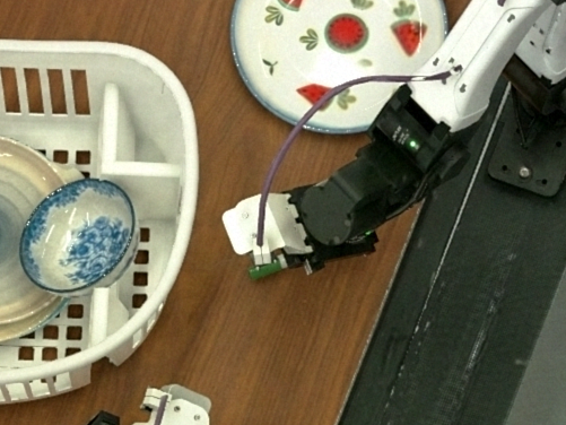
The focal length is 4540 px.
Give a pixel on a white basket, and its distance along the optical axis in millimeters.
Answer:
[150,145], 4318 millimeters

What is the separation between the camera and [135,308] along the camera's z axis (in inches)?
168.48

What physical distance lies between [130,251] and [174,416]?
0.903ft

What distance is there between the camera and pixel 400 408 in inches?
166.76

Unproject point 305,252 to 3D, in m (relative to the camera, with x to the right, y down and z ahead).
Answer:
(0.021, 0.037, 4.147)

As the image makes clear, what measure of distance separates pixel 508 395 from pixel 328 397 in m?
0.169

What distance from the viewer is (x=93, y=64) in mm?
4214

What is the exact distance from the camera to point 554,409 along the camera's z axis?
166.49 inches

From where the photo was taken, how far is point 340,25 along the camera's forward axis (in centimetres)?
436.5

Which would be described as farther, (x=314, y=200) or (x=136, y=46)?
(x=136, y=46)

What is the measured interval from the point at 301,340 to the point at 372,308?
2.93 inches

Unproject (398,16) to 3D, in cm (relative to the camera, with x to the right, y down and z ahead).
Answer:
(11.1, -18.9, 436.6)

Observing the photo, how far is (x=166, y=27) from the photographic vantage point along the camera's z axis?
4.375 metres

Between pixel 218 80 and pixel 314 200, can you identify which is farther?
pixel 218 80

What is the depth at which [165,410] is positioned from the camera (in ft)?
12.954

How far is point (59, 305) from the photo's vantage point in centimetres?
426.1

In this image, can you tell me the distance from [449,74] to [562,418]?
40.3cm

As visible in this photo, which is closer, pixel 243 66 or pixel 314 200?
pixel 314 200
